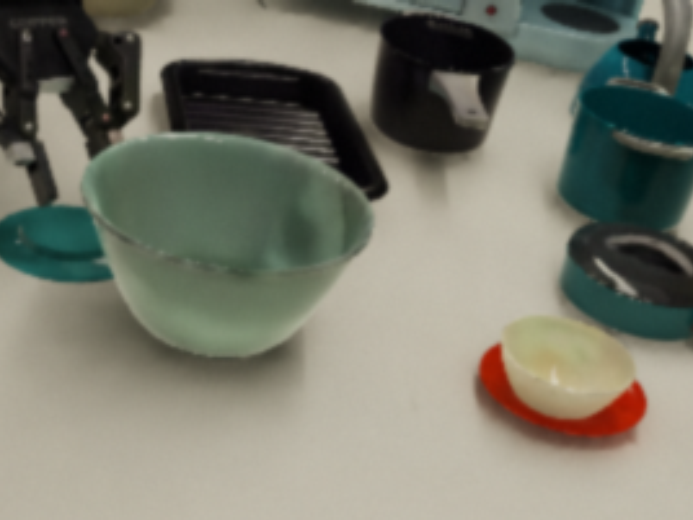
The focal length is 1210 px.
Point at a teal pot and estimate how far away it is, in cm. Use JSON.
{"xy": [652, 151], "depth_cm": 88.9}
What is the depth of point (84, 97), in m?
0.76
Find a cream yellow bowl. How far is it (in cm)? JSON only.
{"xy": [567, 371], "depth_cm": 74.5}
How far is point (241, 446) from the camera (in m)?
0.65
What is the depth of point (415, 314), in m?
0.80
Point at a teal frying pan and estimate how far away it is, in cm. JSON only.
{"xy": [606, 301], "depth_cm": 81.4}
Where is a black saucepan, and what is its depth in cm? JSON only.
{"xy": [415, 89], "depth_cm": 97.4}
